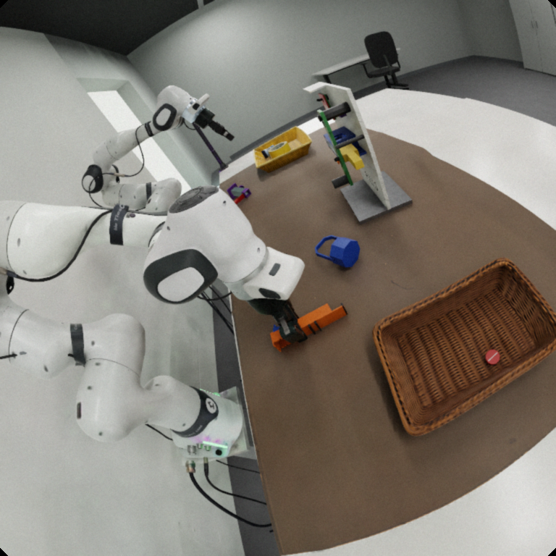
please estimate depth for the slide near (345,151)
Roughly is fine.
57 cm.
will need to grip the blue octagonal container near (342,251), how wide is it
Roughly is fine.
6 cm.
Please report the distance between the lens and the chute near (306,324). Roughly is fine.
53 cm.
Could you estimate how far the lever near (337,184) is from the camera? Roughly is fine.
62 cm.
